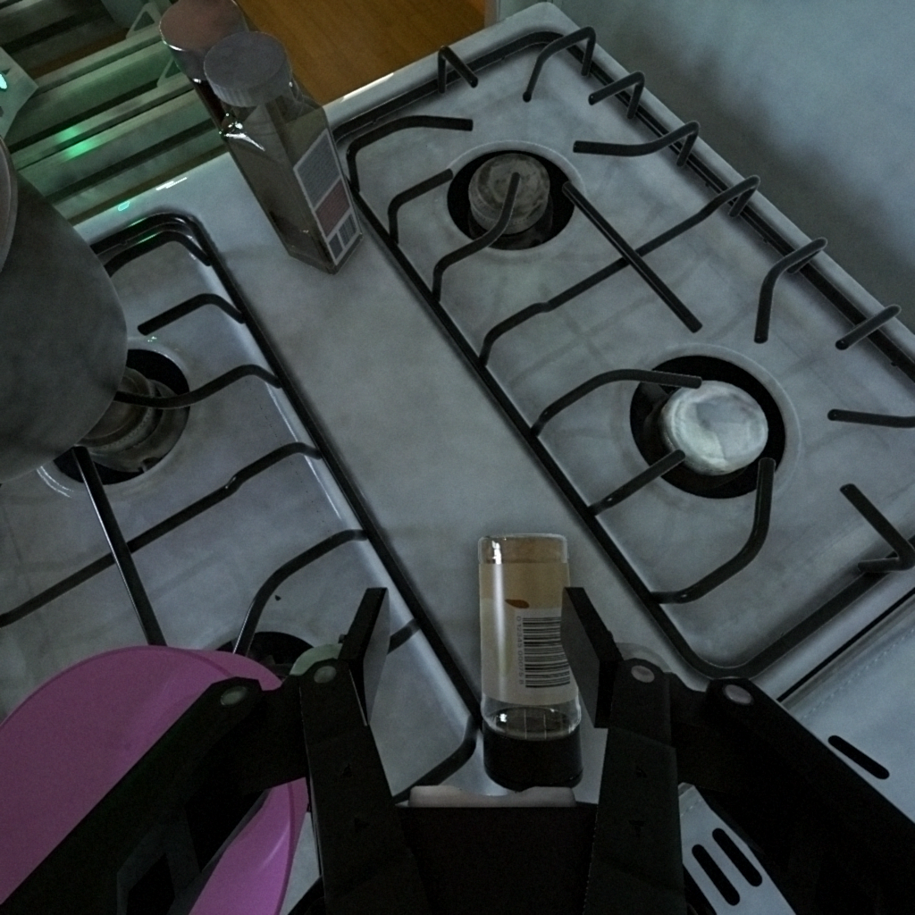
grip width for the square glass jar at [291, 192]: 2.1 inches
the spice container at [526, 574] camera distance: 7.1 inches
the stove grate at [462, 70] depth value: 11.4 inches
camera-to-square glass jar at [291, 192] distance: 8.4 inches
